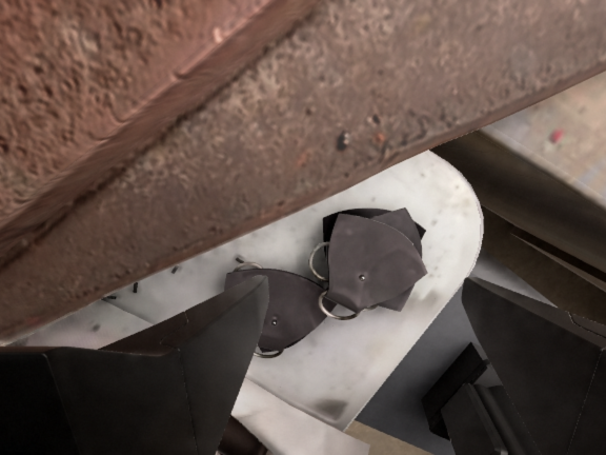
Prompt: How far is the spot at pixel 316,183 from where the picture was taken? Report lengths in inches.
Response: 4.9 in.

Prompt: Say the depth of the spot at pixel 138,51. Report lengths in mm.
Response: 94 mm.

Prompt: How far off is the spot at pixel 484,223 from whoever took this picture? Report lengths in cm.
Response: 87.8 cm.

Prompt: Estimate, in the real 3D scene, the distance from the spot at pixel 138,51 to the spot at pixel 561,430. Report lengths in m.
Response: 0.150 m.

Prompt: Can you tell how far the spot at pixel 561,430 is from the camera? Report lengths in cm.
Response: 5.8 cm.

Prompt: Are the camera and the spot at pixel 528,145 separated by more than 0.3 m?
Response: No.

